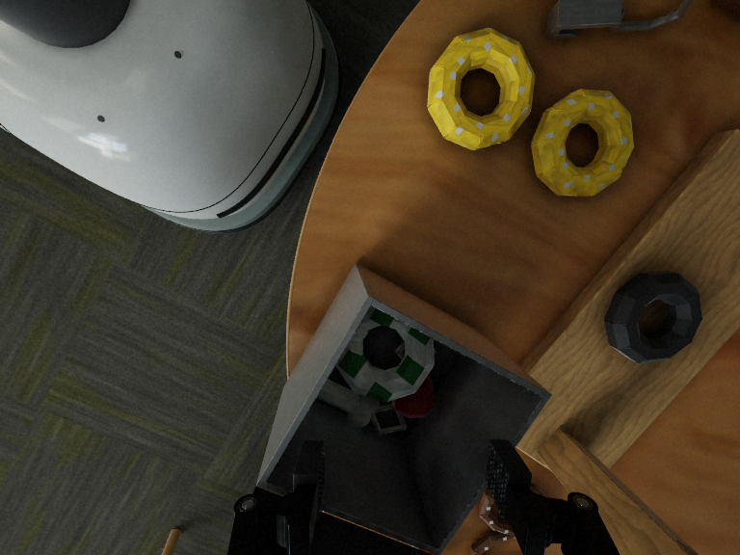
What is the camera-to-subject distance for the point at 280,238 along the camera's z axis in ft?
3.076

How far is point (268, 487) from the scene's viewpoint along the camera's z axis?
133 mm

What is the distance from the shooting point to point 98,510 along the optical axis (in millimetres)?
1046

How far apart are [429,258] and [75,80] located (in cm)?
51.5

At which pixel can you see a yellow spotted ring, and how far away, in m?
(490,127), 0.171 m

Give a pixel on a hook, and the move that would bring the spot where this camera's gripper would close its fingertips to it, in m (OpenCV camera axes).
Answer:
[561,24], offset (0.081, -0.195, 0.042)

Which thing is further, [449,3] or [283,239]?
[283,239]

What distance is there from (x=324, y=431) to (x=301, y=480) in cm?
7.3

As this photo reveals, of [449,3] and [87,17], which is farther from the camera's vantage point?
[87,17]

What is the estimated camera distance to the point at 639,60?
18.7 centimetres

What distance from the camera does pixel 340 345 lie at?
124 millimetres

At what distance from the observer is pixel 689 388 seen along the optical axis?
0.777ft

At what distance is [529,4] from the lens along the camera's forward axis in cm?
17.6

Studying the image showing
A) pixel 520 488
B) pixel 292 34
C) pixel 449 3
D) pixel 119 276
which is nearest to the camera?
pixel 520 488

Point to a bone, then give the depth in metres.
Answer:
[356,407], 0.194 metres

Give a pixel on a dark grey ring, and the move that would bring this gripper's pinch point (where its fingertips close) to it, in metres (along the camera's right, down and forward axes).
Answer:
(682, 303), offset (0.165, -0.056, 0.067)

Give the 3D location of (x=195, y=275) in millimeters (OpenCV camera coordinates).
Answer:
(-485, -7, 933)

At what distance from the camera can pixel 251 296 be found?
96.2 cm

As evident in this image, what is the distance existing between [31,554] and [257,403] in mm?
863

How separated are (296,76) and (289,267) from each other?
1.644 ft

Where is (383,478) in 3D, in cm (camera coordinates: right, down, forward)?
(0.7, 10.3, 17.2)
